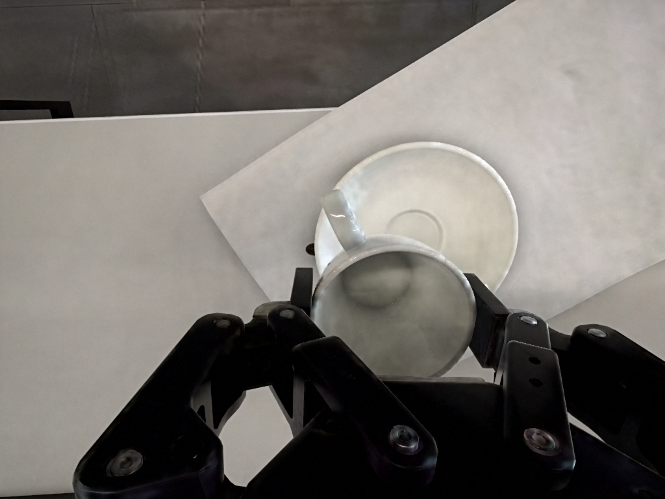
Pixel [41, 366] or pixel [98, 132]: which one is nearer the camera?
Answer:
pixel [98, 132]
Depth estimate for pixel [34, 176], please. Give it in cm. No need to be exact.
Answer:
approximately 23 centimeters
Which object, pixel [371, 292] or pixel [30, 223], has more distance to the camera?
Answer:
pixel [30, 223]
